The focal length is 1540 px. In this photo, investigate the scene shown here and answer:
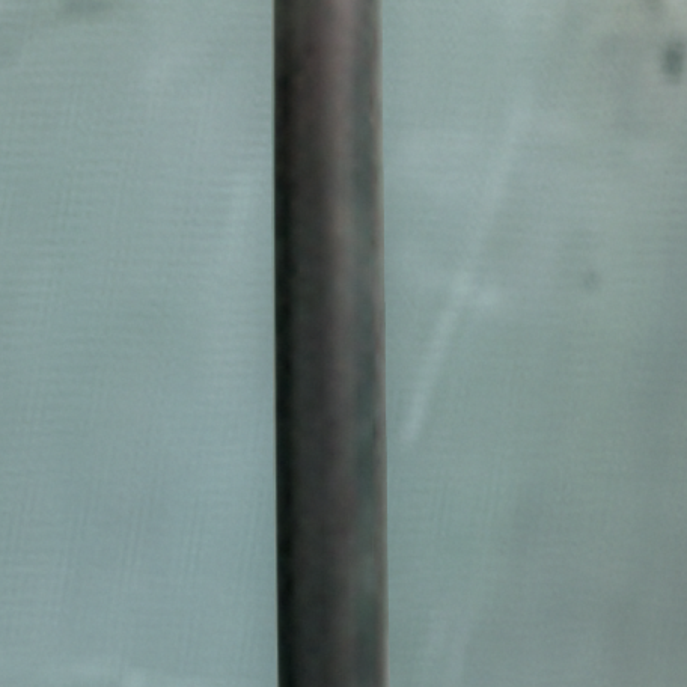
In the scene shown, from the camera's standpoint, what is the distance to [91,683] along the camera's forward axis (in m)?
0.152

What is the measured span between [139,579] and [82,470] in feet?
0.040

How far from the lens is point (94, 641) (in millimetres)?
152

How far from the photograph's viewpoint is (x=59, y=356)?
15.3 cm

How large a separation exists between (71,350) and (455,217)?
0.041m

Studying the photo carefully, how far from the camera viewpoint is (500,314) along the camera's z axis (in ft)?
0.511

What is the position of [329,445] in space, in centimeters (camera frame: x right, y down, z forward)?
(-0.1, 0.5, 7.8)

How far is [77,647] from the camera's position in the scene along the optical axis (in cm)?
15.2

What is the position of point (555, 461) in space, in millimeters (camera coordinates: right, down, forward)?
(21, 12, 155)

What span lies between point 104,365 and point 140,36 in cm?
3.3

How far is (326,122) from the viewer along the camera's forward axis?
0.079 m

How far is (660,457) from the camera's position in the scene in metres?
0.156

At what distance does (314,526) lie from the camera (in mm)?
78

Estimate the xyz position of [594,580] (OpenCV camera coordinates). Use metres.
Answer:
(0.025, 0.024, 0.155)

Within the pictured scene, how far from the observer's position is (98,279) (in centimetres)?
15.4
